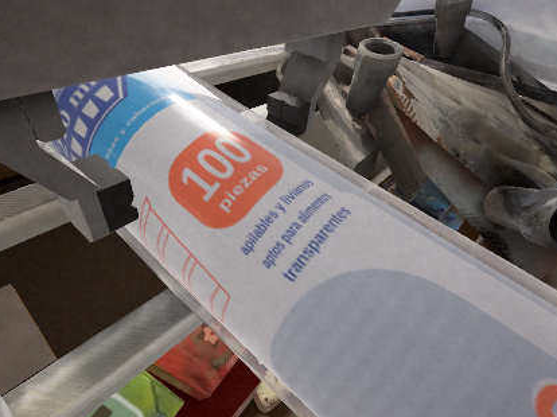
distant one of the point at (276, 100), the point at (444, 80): point at (444, 80)
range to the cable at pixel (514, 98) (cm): 19.3
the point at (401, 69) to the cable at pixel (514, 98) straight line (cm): 8.0
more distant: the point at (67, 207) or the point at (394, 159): point at (394, 159)
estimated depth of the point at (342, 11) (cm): 11.2
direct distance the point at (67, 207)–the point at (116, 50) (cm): 5.0
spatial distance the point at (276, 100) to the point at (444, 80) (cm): 13.8
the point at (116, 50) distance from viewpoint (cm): 6.1
